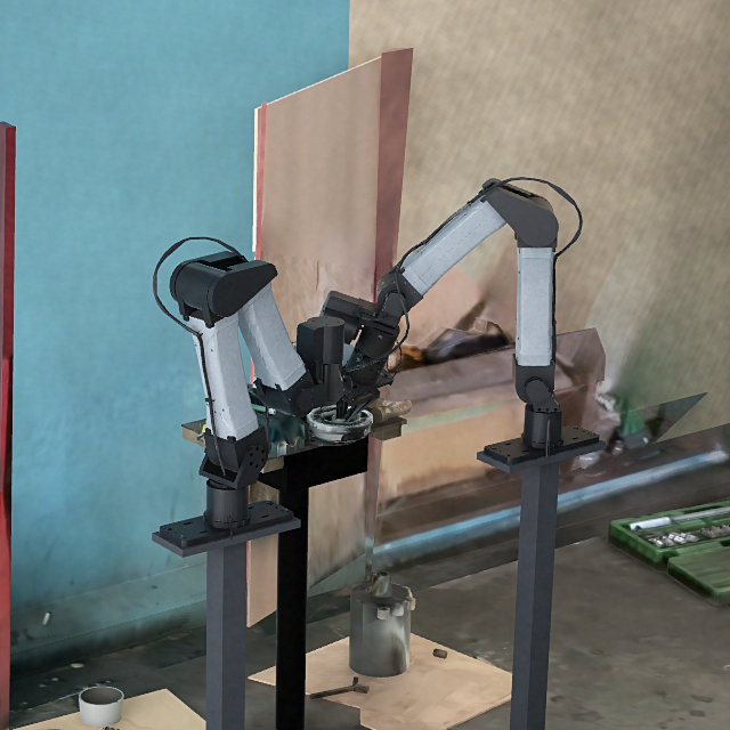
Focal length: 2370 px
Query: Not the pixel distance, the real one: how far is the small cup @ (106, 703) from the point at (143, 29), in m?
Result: 1.20 m
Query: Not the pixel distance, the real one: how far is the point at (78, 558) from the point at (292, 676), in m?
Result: 0.59 m
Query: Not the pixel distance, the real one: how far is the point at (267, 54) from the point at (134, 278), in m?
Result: 0.49 m
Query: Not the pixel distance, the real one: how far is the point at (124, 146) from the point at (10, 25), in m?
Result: 0.33 m
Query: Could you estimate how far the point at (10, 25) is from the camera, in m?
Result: 4.09 m
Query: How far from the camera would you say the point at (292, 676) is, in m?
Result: 4.08 m
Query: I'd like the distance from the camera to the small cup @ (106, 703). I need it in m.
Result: 4.17 m
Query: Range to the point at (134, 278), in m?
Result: 4.38 m
